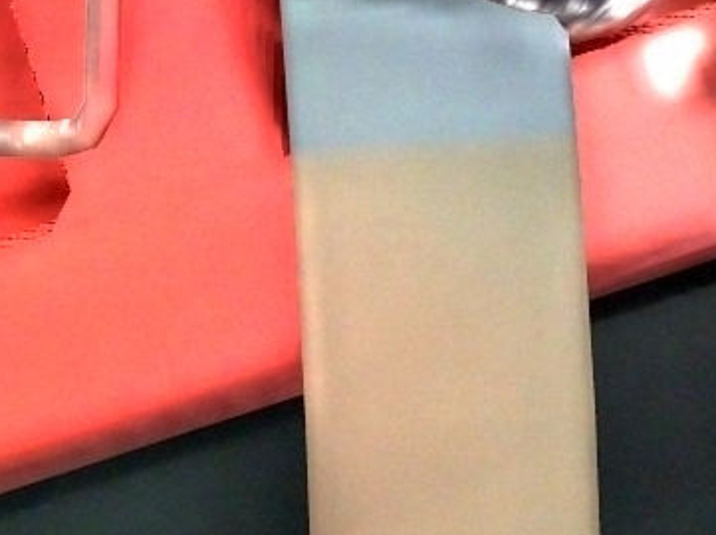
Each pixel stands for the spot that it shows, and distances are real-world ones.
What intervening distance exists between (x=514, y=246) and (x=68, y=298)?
0.108ft

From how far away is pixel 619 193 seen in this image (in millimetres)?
103

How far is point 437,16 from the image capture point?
0.103m

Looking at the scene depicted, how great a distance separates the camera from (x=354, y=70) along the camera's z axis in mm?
103

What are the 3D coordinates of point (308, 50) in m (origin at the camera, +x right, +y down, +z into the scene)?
(-0.004, -0.016, 0.103)

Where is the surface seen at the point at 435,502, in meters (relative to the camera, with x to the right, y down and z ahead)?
(0.005, 0.017, 0.101)

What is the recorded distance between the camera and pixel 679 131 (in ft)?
0.336

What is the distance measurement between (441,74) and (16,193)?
3.9 cm

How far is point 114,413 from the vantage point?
105 mm

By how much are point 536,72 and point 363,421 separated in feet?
0.091

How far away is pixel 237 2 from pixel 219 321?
0.078ft

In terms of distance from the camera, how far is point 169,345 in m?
0.104

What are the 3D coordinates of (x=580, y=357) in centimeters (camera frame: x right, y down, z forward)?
(1.6, 0.6, 10.0)

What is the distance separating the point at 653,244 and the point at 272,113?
1.17 inches

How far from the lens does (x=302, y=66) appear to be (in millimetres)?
103

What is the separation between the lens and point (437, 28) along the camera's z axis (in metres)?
0.103

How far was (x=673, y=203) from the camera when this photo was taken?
0.102m
